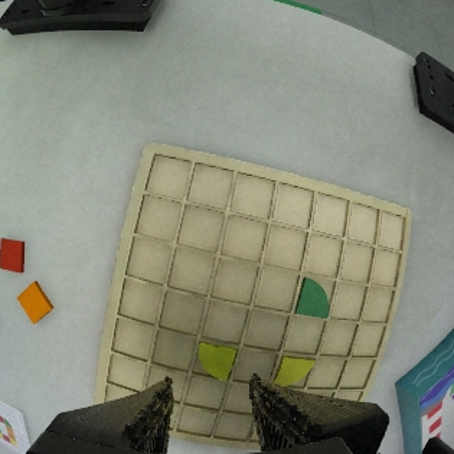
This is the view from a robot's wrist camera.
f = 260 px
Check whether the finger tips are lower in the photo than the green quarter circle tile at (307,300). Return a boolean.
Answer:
true
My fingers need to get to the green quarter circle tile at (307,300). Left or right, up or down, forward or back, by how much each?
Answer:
right: 2.7 in / up: 1.2 in / forward: 2.0 in
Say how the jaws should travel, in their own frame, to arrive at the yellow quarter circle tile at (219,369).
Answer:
right: 0.3 in / down: 0.7 in / forward: 2.0 in
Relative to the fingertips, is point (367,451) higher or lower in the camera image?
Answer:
lower
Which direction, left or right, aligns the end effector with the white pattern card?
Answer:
left
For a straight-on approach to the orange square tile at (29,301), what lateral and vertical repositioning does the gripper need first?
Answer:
left: 5.6 in / up: 0.8 in
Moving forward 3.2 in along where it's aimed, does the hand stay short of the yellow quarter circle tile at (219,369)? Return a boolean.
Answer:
false
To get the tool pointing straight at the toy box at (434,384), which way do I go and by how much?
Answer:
right: 7.4 in / down: 2.2 in
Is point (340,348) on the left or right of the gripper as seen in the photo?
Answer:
right
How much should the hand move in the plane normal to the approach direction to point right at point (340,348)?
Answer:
right: 4.0 in / down: 0.5 in
